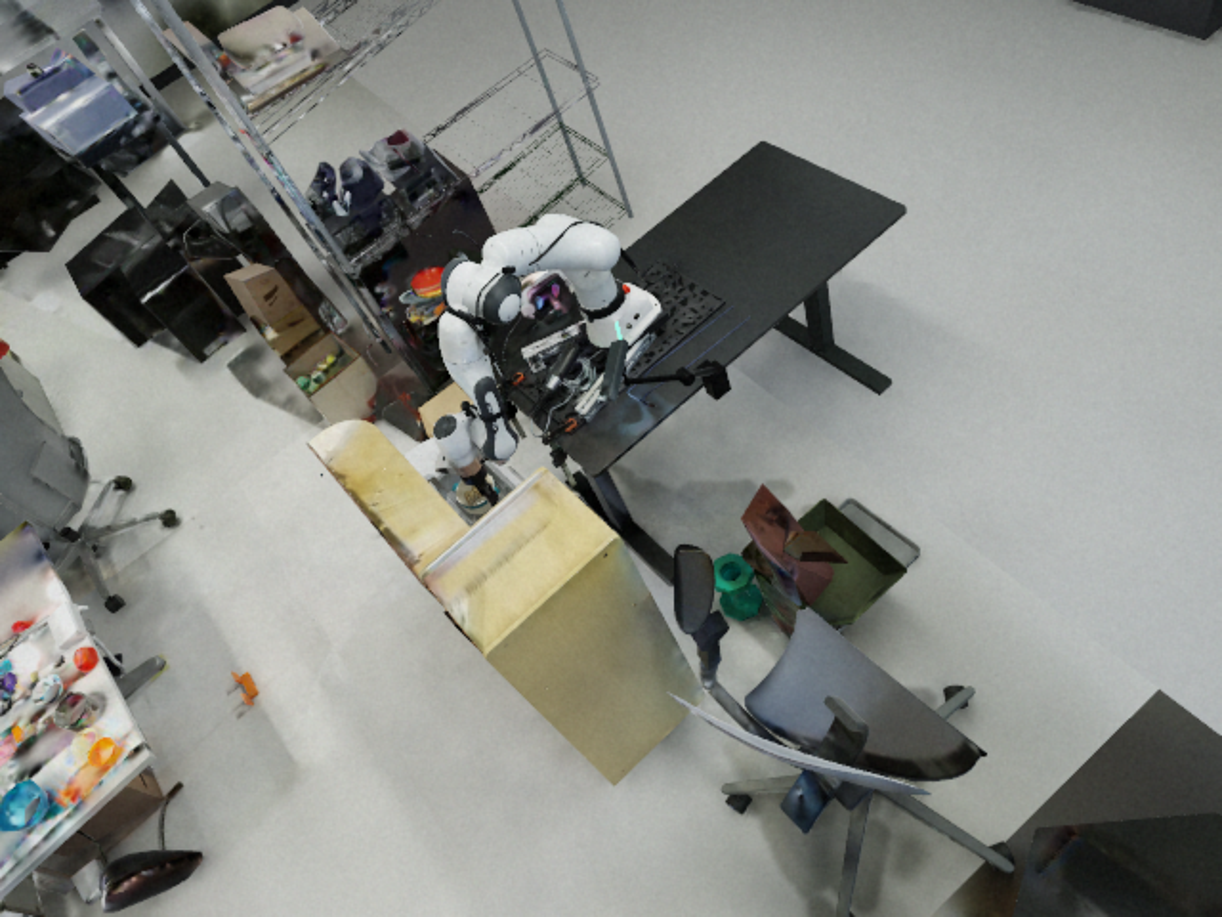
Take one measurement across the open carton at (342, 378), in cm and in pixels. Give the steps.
Real size ≈ 26.8 cm
Endpoints: (313, 403), (365, 361)
Size in the image = √((365 - 313)² + (403 - 361)²) = 67 px
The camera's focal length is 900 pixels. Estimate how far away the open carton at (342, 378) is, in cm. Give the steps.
Depth = focal length × real size / size in the image = 900 × 26.8 / 67 = 360.0 cm
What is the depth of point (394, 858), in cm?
273.8
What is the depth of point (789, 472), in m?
3.12
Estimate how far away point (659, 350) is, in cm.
255.3
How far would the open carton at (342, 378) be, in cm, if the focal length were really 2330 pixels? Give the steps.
Depth = focal length × real size / size in the image = 2330 × 26.8 / 67 = 932.0 cm
